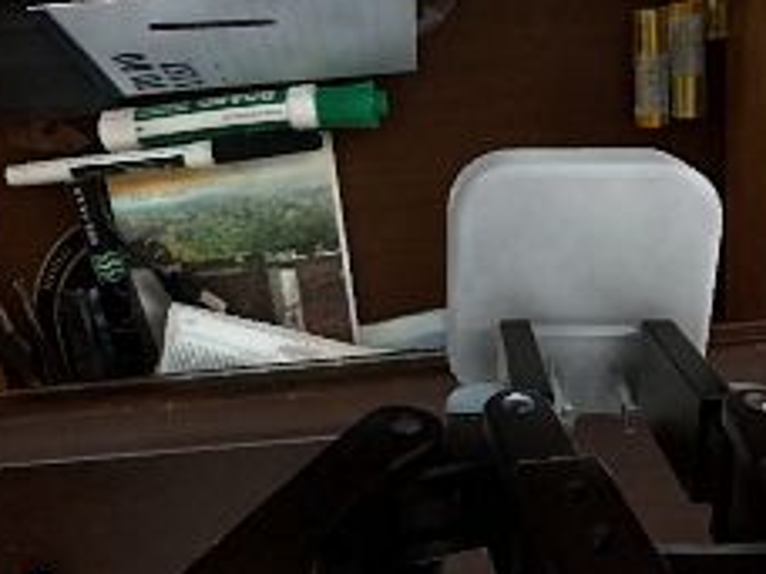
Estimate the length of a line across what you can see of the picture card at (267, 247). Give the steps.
Real size ≈ 8.7 cm
Endpoints: (155, 264), (345, 237)
Apparent size = √((345 - 155)² + (264 - 237)²) = 192 px
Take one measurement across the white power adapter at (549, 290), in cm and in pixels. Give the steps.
Real size ≈ 5.9 cm
Endpoints: (446, 290), (712, 290)
Apparent size = 712 - 446 = 266 px
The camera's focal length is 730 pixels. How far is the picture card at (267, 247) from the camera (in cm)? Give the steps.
Distance from the camera = focal length × real size / apparent size = 730 × 8.7 / 192 = 33.1 cm
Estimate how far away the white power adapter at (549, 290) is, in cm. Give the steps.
Distance from the camera = focal length × real size / apparent size = 730 × 5.9 / 266 = 16.2 cm
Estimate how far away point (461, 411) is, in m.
0.129
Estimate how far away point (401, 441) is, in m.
0.110
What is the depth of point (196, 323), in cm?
31.6
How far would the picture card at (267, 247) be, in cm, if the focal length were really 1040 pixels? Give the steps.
Distance from the camera = focal length × real size / apparent size = 1040 × 8.7 / 192 = 47.1 cm
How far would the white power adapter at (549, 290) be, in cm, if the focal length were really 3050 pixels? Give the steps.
Distance from the camera = focal length × real size / apparent size = 3050 × 5.9 / 266 = 67.7 cm
